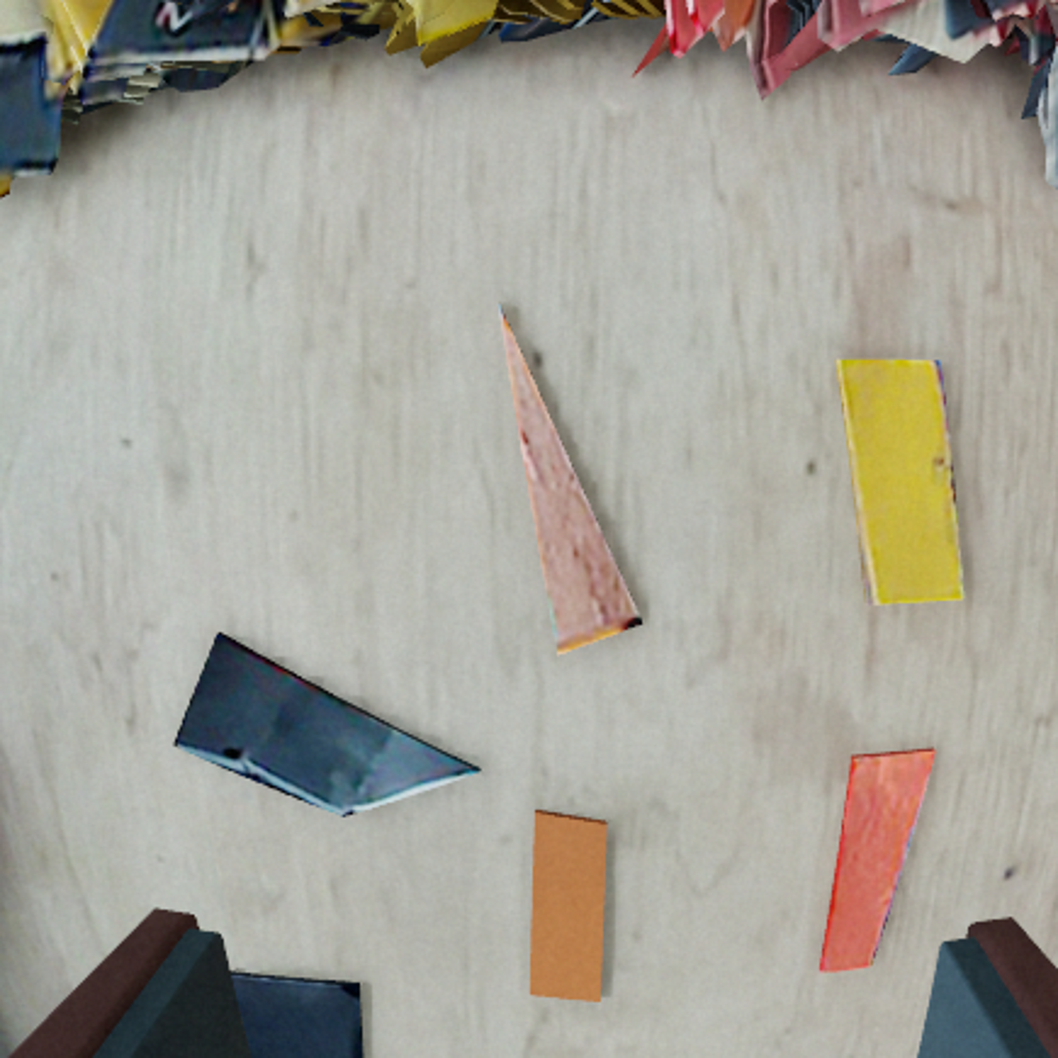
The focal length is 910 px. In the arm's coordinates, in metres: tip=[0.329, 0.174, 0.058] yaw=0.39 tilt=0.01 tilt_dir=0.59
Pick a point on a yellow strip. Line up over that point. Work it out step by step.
Yellow strip: pixel (908, 460)
Going straight down, the gripper lands at: (592, 654)
Gap right in the image ≈ 0.066 m
Gap up in the image ≈ 0.041 m
Image right, in the arm's axes = (cos(yaw), sin(yaw)) = (cos(0.39), sin(0.39)) = (0.925, 0.380)
Image up, in the arm's axes = (-sin(yaw), cos(yaw)) = (-0.380, 0.925)
Move = gap right × image right + gap up × image up = 0.066 × (0.925, 0.380) + 0.041 × (-0.380, 0.925) = (0.045, 0.063) m
Target = tip + move = (0.329, 0.174) + (0.045, 0.063) = (0.374, 0.237) m
Distance to move = √(0.045² + 0.063²) = 0.077 m
Lined up to begin with (within 0.02 m)? 0.077 ≥ 0.02, so no
